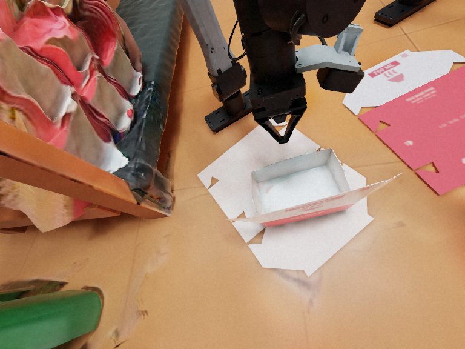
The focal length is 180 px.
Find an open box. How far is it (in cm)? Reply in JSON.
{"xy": [301, 185], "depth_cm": 42.1}
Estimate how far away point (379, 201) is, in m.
0.373
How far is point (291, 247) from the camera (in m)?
0.377
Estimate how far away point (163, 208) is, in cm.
46.5
